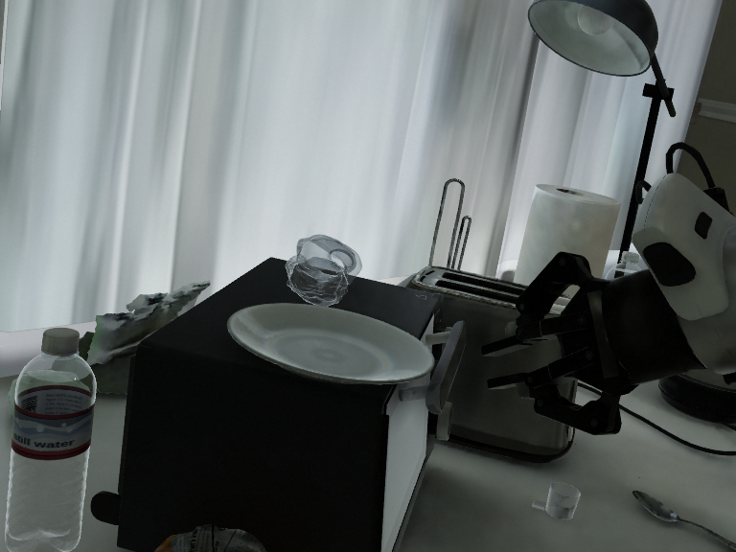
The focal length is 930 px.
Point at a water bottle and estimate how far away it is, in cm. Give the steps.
Pixel: (46, 417)
Edges: (11, 448), (89, 454)
Size in the image = sqrt((89 - 11)^2 + (454 - 448)^2) = 78 px
Real size: about 6.1 cm
Distance = focal length * real size / size in the image = 930 * 6.1 / 78 = 72.7 cm
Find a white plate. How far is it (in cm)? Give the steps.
Pixel: (345, 354)
Edges: (227, 327), (434, 362)
Size in the image = sqrt((434 - 227)^2 + (362 - 327)^2) = 210 px
Real size: about 17.0 cm
Distance = focal length * real size / size in the image = 930 * 17.0 / 210 = 75.3 cm
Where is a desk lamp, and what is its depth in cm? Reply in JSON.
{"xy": [619, 27], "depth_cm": 152.5}
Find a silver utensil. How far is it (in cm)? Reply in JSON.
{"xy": [647, 501], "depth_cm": 106.8}
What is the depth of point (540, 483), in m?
1.08
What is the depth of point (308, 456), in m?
0.72
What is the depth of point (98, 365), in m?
1.11
